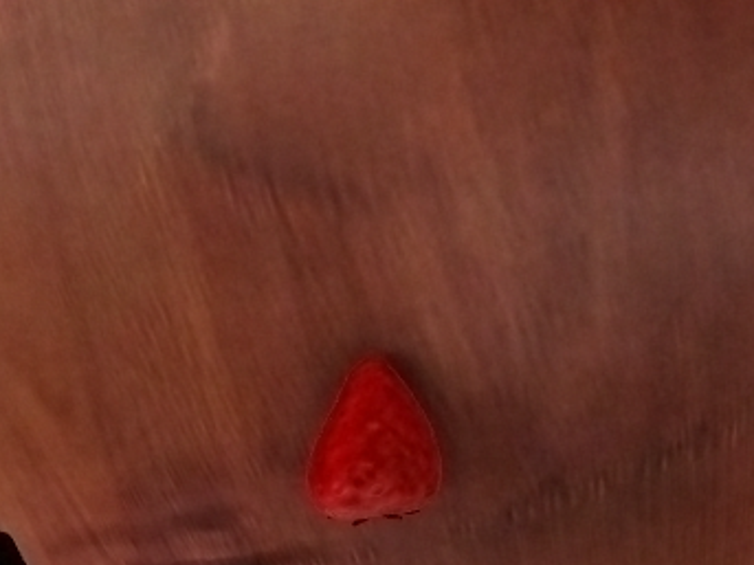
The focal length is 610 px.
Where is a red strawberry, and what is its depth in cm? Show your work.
Location: (383, 436)
Opposite edges: (349, 520), (412, 393)
Apparent size = √((412 − 349)² + (520 − 393)²) = 142 px
True size ≈ 4.1 cm
Distance = focal length × true size ÷ apparent size = 610 × 4.1 ÷ 142 = 17.6 cm
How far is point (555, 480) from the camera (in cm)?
20.7
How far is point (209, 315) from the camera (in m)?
0.184
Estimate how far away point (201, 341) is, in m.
0.187
